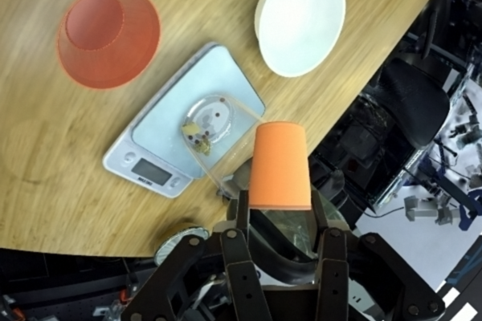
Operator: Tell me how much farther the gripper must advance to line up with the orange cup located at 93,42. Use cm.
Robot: About 9.0 centimeters.
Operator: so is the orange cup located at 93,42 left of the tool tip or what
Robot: Yes.
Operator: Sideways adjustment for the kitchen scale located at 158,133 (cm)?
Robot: Left: 12.7 centimeters.
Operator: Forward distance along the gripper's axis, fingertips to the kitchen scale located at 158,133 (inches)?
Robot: About 5.1 inches.
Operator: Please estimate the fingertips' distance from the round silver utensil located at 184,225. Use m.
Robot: About 0.332 meters.
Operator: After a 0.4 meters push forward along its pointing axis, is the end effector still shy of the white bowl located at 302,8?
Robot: No.
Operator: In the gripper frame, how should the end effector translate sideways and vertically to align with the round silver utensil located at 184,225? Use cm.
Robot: Left: 14.5 centimeters, then down: 21.6 centimeters.
